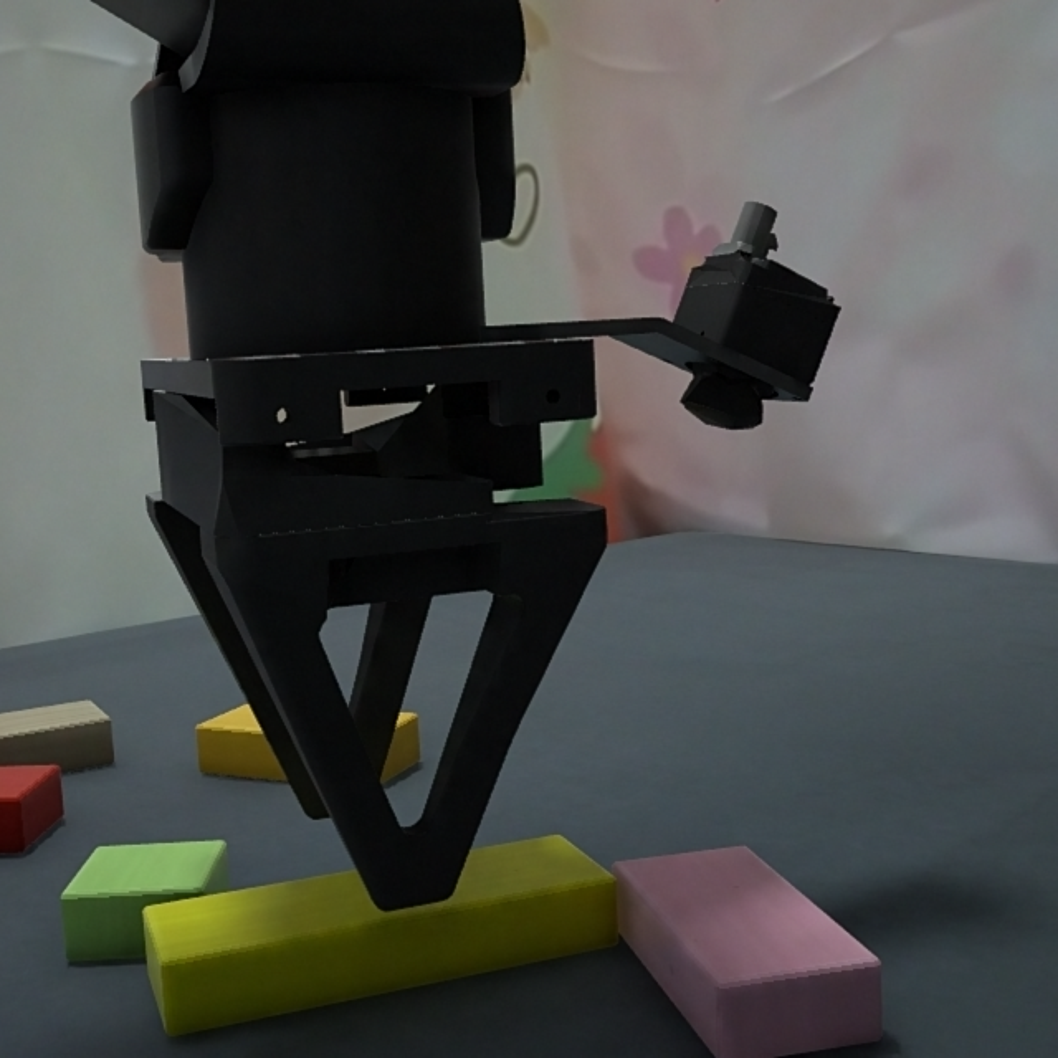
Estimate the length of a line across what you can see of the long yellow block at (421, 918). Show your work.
True size ≈ 9.4 cm
Edges: (148, 973), (616, 880)
Size in the image = sqrt((616 - 148)^2 + (973 - 880)^2) = 477 px
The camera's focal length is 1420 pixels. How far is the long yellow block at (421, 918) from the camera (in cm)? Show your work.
Distance from the camera = focal length * true size / size in the image = 1420 * 9.4 / 477 = 28.0 cm
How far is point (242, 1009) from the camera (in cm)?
26.6
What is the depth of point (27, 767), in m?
0.392
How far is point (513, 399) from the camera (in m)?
0.233
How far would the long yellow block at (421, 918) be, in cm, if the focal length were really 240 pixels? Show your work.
Distance from the camera = focal length * true size / size in the image = 240 * 9.4 / 477 = 4.7 cm
